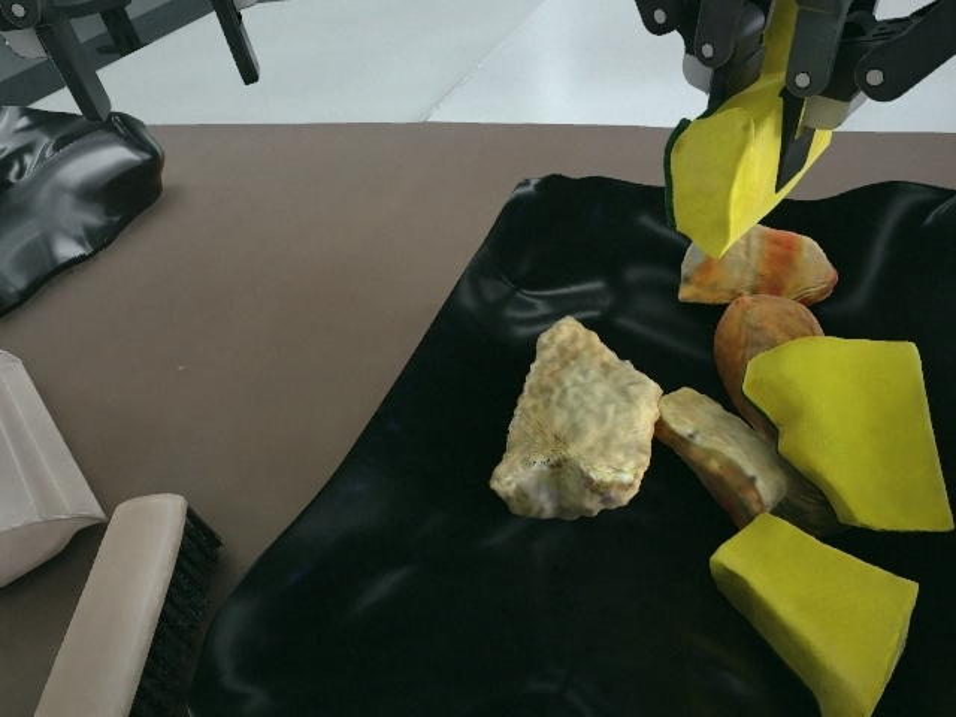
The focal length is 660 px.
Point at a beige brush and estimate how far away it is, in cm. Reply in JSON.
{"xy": [114, 640], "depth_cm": 27.6}
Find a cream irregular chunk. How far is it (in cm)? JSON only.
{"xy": [571, 465], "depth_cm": 24.1}
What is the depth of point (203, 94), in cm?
98.2
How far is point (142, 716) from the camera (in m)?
0.278
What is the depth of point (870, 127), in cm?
58.3
